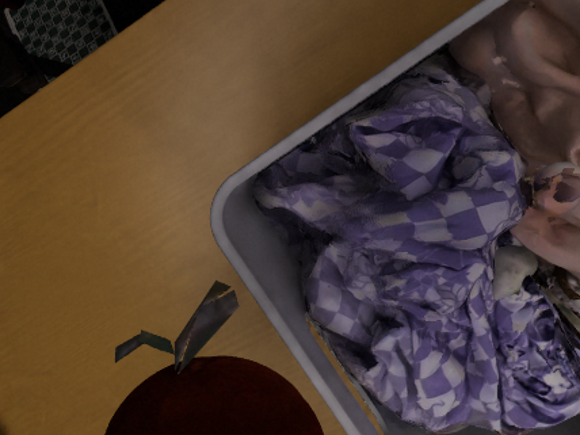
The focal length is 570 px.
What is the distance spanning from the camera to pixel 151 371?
1.569ft

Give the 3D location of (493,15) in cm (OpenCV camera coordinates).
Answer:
(10.7, -10.7, 32.2)

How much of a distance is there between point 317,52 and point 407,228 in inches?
7.17

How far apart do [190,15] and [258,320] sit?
24.2cm

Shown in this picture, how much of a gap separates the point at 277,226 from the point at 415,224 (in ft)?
0.39

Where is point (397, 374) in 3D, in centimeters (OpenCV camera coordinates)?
(6.5, 9.6, 35.1)

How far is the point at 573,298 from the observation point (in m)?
0.34

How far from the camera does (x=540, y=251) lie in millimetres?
328

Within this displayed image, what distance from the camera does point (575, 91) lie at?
298mm

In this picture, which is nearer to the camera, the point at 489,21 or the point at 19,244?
the point at 489,21

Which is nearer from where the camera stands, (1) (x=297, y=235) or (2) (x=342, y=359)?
(2) (x=342, y=359)

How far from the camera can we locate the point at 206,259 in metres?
0.46

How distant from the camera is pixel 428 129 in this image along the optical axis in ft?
1.04

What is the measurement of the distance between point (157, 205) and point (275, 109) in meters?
0.12

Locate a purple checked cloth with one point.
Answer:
(403, 287)

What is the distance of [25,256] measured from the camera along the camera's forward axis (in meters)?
0.46

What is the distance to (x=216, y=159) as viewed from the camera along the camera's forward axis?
444mm

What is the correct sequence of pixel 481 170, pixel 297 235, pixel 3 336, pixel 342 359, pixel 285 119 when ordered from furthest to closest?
pixel 3 336
pixel 285 119
pixel 297 235
pixel 342 359
pixel 481 170
